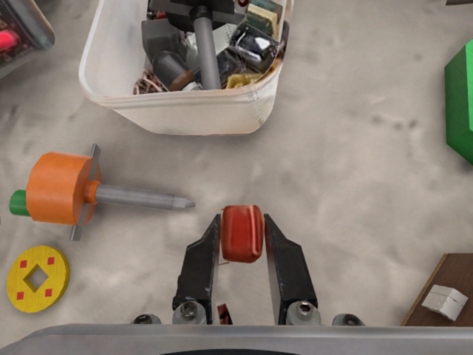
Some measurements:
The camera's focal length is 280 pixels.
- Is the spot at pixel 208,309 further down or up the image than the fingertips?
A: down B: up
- A
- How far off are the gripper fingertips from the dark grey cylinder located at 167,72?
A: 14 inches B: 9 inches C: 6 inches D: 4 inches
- D
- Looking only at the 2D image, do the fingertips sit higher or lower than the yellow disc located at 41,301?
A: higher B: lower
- A
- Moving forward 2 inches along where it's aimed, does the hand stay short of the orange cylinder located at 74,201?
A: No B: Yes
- A
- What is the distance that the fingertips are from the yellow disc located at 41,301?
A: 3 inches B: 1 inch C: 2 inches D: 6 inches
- D
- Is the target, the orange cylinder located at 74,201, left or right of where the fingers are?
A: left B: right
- A
